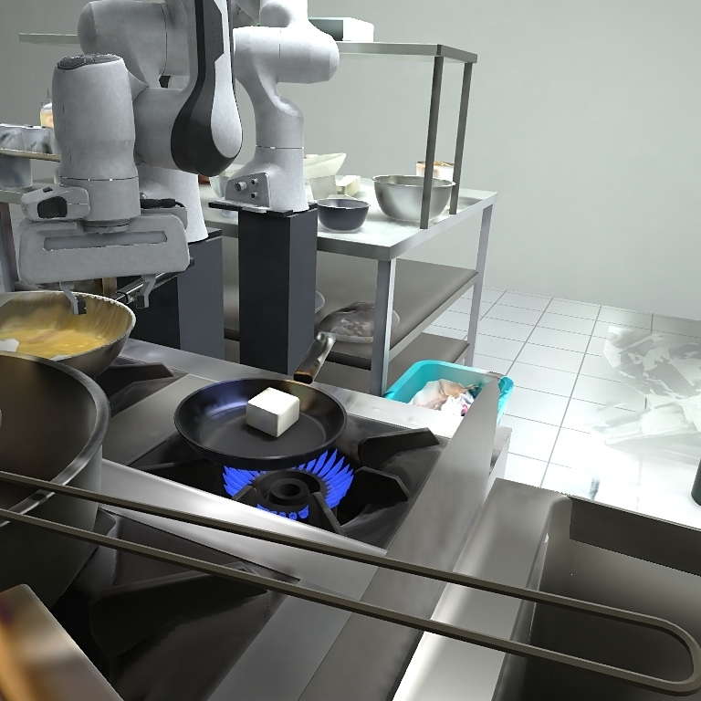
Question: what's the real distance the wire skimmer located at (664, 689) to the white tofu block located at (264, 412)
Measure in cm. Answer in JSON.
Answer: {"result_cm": 58.8}

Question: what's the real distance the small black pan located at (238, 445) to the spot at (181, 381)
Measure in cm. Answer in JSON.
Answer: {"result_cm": 23.8}

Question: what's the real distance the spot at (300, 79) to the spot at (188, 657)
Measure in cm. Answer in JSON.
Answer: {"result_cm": 133.8}

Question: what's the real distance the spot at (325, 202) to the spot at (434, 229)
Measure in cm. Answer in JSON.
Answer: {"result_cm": 34.5}

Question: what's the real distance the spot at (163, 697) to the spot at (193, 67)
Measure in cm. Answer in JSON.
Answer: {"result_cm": 66.6}

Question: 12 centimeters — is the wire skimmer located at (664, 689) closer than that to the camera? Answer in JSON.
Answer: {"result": false}

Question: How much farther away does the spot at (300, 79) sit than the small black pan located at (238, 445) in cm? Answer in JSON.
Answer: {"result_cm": 72.3}

